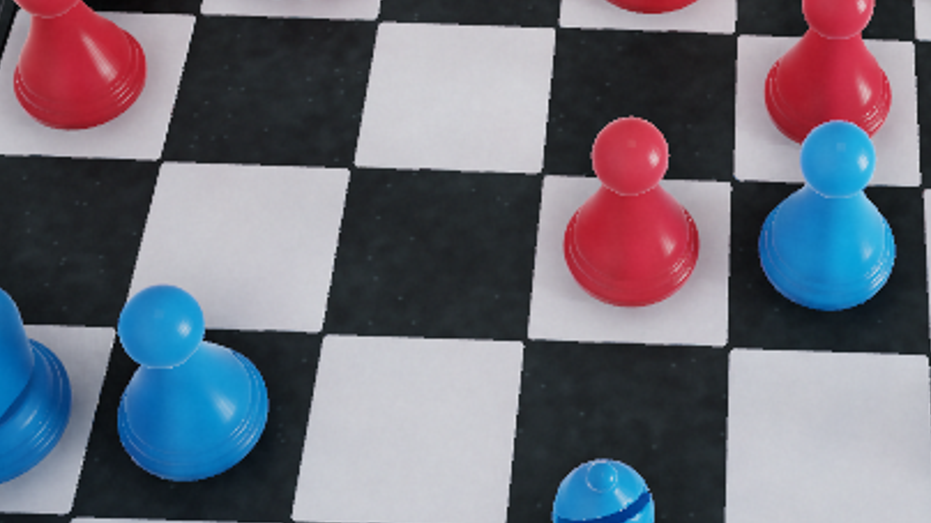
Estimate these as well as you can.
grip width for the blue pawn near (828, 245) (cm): 1.3
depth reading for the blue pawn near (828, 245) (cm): 20.9
